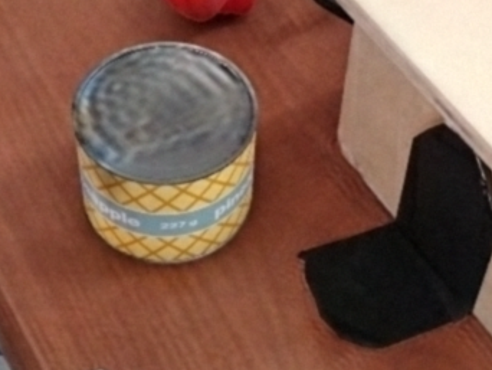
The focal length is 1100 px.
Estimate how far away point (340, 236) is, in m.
0.434
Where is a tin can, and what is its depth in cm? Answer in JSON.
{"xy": [125, 114], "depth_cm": 39.4}
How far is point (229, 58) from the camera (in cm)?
48.6
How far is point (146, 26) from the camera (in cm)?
49.1
